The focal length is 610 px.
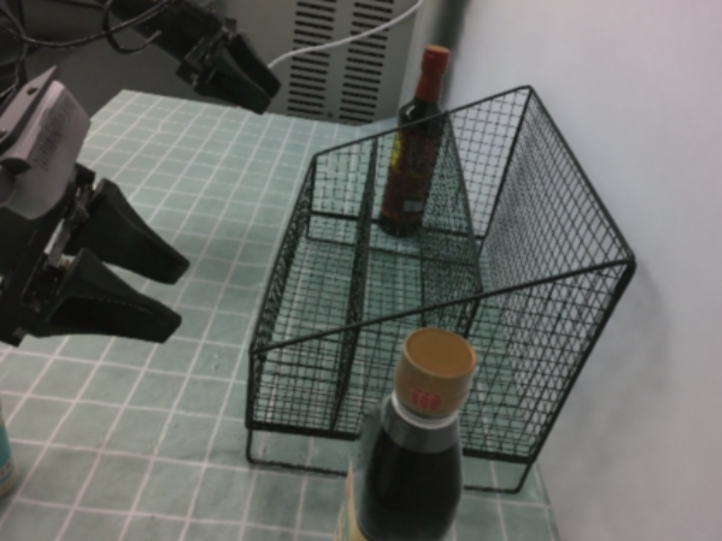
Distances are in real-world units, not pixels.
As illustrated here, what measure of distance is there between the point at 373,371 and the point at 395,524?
1.057ft

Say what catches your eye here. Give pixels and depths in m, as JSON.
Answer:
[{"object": "black wire rack", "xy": [253, 378], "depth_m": 0.436}, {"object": "dark vinegar bottle", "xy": [399, 480], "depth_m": 0.266}]

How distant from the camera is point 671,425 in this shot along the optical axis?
0.346 m

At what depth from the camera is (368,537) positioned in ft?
0.928

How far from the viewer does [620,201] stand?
1.458 ft

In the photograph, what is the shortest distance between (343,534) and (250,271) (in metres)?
0.422

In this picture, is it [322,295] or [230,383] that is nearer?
[230,383]

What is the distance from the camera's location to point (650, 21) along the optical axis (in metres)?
0.436

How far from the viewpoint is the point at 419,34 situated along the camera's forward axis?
1.939 metres

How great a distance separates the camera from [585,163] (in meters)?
0.518

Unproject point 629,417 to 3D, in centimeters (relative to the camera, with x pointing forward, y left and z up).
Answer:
(39.3, -17.7, -9.7)

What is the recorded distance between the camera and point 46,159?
26.2 cm

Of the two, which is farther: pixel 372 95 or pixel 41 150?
pixel 372 95

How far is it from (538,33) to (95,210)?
547 millimetres

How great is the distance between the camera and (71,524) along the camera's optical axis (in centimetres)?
42.7

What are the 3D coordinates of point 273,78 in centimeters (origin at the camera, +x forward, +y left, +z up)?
(71.0, 10.2, 22.4)

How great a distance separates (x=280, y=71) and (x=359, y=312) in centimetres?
90.3
